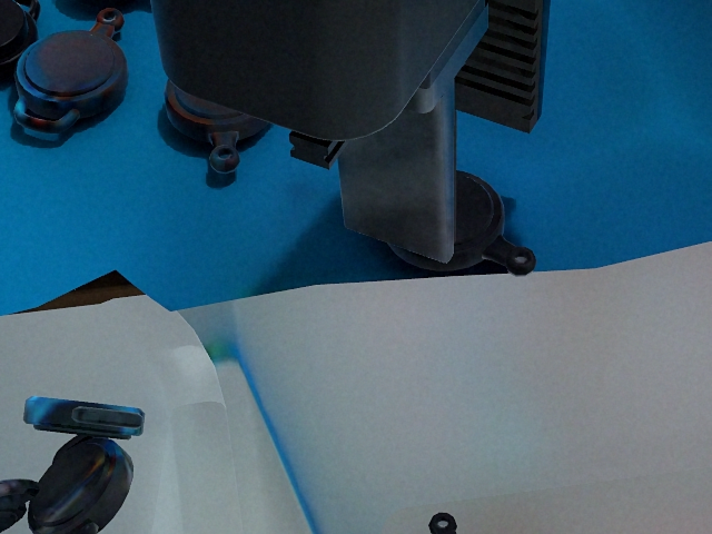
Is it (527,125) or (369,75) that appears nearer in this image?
(369,75)

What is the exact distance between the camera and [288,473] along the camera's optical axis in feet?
1.45

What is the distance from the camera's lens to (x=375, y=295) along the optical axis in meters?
0.47

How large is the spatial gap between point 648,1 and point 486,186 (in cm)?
7.9

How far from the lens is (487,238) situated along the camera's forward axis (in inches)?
16.55

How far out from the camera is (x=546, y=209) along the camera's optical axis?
1.428ft

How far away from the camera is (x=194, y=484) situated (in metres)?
0.40

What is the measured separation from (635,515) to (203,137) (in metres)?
0.14

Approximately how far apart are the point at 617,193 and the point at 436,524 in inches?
3.84

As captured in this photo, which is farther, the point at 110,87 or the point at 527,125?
the point at 110,87

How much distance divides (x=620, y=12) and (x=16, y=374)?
165 millimetres

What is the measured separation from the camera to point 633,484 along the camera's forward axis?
1.620ft

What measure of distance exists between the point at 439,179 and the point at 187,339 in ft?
0.24

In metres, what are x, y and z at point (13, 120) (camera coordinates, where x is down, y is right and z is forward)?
(-0.034, -0.078, 0.459)

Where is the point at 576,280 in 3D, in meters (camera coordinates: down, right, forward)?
(0.003, 0.052, 0.472)

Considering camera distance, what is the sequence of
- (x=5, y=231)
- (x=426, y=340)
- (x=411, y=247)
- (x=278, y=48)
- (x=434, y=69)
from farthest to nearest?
(x=426, y=340), (x=5, y=231), (x=411, y=247), (x=434, y=69), (x=278, y=48)

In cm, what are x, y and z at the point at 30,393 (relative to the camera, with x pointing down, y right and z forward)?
(2.9, -7.5, 46.0)

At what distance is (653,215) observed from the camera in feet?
1.42

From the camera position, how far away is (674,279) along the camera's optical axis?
0.47m

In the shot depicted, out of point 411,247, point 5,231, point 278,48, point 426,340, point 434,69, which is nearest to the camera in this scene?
point 278,48

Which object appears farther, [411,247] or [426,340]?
[426,340]

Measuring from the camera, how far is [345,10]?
0.966ft

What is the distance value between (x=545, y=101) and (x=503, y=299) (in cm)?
4.8
